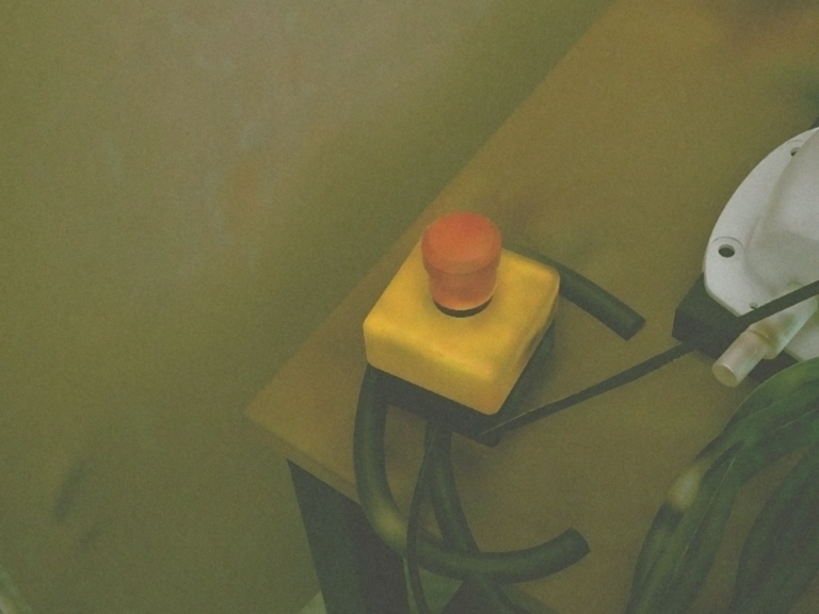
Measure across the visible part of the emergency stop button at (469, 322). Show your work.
Real size ~ 9.6 cm
Edge pixels: (409, 412), (517, 253)
Size in the image = sqrt((517 - 409)**2 + (412 - 253)**2) = 192 px
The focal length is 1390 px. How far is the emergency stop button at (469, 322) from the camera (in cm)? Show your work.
Distance from the camera = focal length * real size / size in the image = 1390 * 9.6 / 192 = 69.5 cm
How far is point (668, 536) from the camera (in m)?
0.610
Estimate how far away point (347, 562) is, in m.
0.820
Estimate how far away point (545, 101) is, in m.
0.828
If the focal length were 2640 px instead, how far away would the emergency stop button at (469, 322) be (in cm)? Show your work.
Distance from the camera = focal length * real size / size in the image = 2640 * 9.6 / 192 = 132.0 cm
